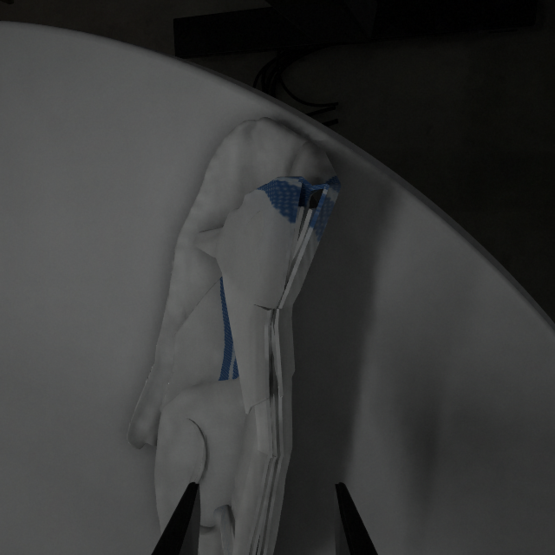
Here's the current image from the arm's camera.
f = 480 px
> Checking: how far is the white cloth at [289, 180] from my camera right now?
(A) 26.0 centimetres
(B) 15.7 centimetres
B
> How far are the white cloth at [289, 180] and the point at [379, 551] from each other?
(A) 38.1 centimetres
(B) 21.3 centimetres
B
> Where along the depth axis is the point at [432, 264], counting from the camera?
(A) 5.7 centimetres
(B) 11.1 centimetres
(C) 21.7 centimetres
C
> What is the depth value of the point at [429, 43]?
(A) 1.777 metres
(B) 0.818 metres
B
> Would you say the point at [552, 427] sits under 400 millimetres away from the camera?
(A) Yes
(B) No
A
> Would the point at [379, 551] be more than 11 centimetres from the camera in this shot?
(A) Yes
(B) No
A
